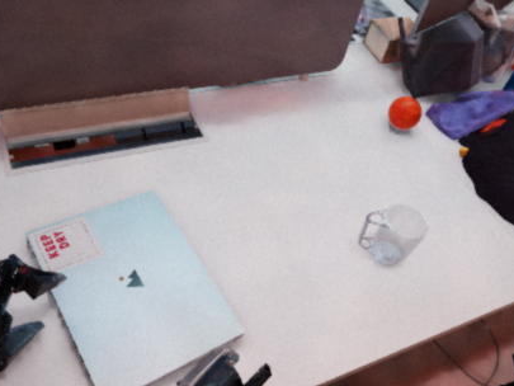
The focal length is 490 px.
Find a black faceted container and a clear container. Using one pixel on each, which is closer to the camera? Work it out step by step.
Black faceted container: at (423, 65), depth ~ 122.0 cm
Clear container: at (385, 248), depth ~ 86.7 cm
Depths: 86.7 < 122.0
Closer: clear container
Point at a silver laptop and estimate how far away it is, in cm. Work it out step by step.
Position in the image: (107, 299)
Opposite edges: (64, 321), (195, 253)
Span in pixels = sqrt((195 - 64)**2 + (321 - 253)**2) = 148 px
Actual span ~ 22.6 cm
Distance = focal length * actual span / span in pixels = 490 * 22.6 / 148 = 74.8 cm
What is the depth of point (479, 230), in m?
1.016
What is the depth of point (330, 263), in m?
0.895
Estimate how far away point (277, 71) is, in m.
1.164
